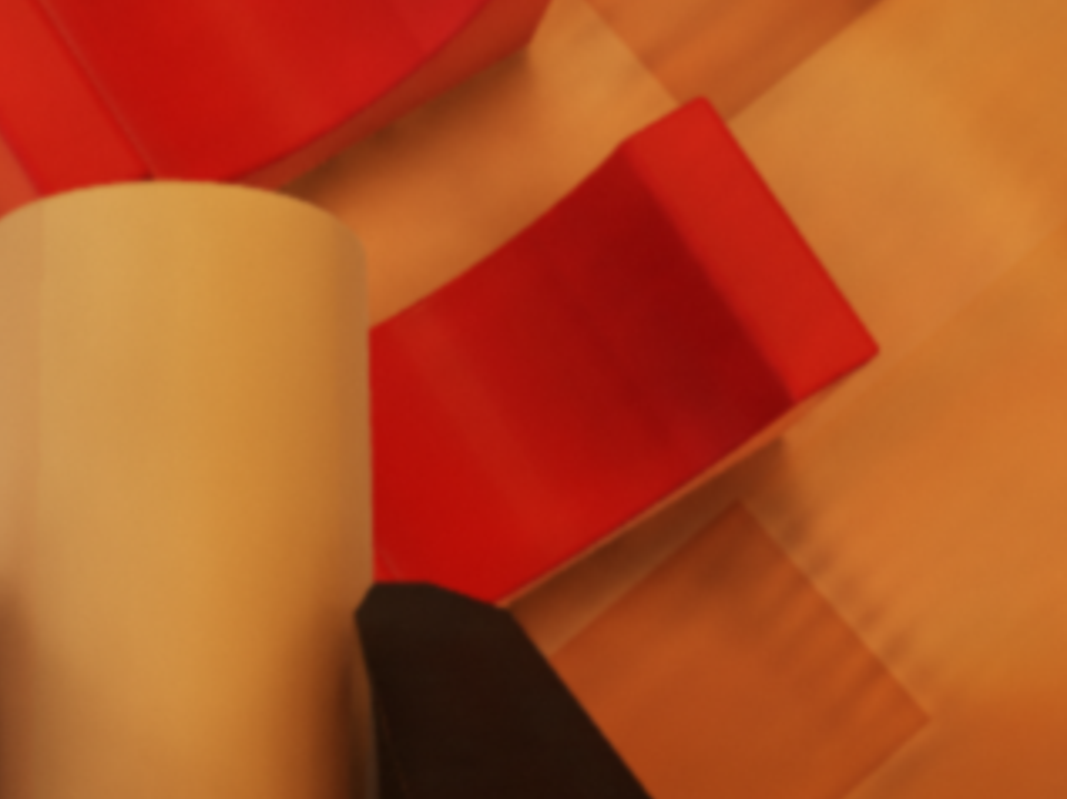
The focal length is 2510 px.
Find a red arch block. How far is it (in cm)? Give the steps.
Location: (498, 454)
Edges: (484, 259), (657, 509)
Apparent span = √((657 − 484)² + (509 − 259)²) = 304 px
Real span ≈ 3.0 cm
Depth = focal length × real span / apparent span = 2510 × 3.0 / 304 = 24.8 cm
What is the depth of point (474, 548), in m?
0.240
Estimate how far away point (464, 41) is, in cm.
25.0
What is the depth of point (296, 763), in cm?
16.4
